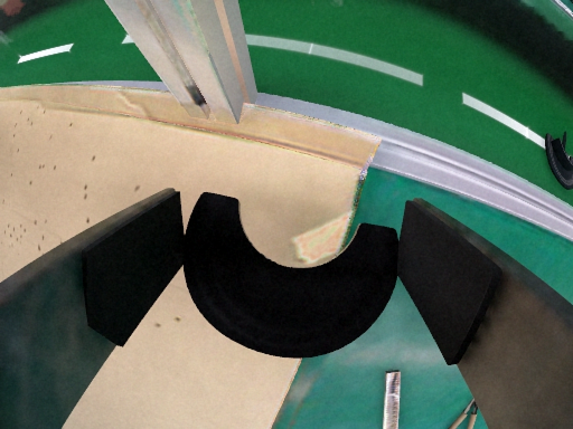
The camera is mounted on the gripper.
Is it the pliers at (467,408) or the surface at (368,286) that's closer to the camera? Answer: surface at (368,286)
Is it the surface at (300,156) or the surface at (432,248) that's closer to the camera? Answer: surface at (432,248)
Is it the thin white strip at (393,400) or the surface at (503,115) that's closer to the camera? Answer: thin white strip at (393,400)
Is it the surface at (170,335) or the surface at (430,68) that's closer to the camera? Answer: surface at (170,335)
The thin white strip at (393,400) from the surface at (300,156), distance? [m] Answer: 0.210
